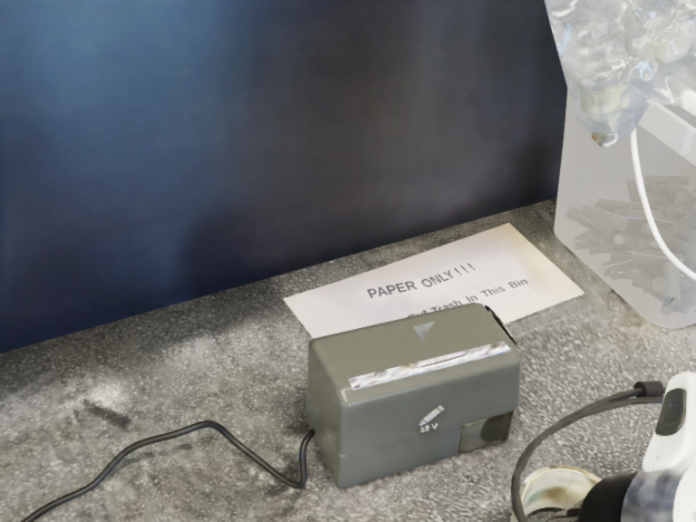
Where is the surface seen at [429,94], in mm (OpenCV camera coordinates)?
(76, -155, 1006)

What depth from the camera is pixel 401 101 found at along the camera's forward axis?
0.99 m

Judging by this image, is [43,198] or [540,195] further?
[540,195]

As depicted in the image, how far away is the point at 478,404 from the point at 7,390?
400 millimetres

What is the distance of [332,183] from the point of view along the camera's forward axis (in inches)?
40.03

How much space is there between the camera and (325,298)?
3.381ft

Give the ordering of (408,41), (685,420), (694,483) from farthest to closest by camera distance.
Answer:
(408,41) > (685,420) > (694,483)

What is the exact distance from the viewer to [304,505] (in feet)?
2.77

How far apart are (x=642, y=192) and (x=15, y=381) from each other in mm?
565

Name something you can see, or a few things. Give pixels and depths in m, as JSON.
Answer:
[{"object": "electric pencil sharpener", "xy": [365, 402], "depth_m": 0.810}, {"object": "black power cable", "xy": [153, 439], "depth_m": 0.846}]

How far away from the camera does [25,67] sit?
805 millimetres

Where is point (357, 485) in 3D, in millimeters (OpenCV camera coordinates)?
(8, 179, 863)

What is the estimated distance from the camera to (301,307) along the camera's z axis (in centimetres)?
101.9

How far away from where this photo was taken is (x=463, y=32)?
98.0 cm

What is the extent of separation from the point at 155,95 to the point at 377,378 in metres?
0.29

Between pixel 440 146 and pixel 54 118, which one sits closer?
pixel 54 118

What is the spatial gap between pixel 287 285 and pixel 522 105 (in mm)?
293

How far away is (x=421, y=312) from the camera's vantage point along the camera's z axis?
1023 mm
